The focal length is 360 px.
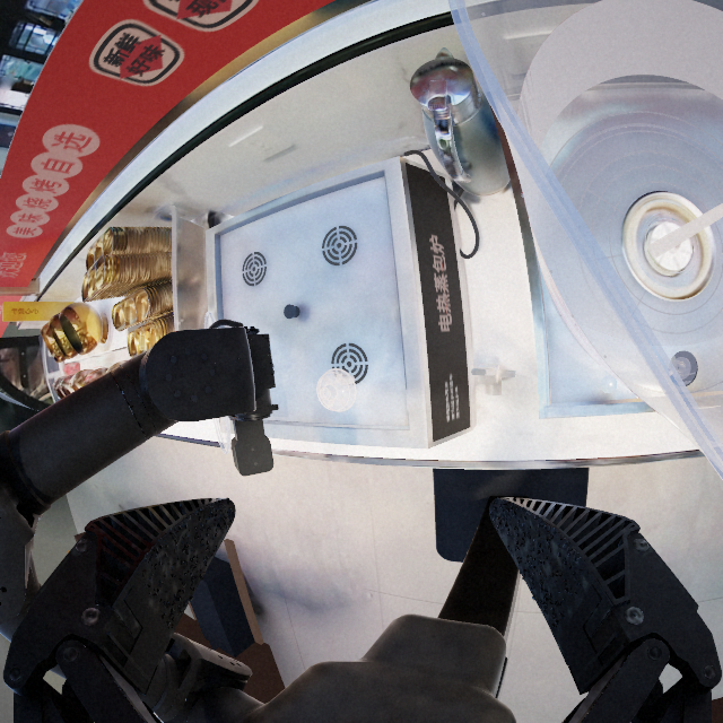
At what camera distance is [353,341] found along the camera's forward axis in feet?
1.966

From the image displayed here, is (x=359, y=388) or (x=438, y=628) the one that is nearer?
(x=438, y=628)

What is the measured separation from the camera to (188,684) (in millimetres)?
240

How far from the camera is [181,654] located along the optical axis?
0.274 meters

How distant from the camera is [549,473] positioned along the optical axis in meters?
1.060

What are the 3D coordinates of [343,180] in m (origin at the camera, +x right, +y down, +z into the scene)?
(-0.030, -0.314, 0.562)

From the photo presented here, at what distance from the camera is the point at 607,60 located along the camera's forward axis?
160 mm

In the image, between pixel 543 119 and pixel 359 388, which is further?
pixel 359 388

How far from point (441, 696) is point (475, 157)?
67.1 centimetres

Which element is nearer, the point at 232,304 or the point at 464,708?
the point at 464,708

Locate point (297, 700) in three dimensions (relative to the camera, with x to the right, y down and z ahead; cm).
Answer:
(-6.5, 34.6, 24.1)

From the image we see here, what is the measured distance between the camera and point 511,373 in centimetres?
59.4

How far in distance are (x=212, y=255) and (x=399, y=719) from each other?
33.86 inches

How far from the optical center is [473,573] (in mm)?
731

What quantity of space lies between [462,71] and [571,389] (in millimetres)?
385

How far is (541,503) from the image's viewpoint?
3.86 inches

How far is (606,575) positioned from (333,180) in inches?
25.20
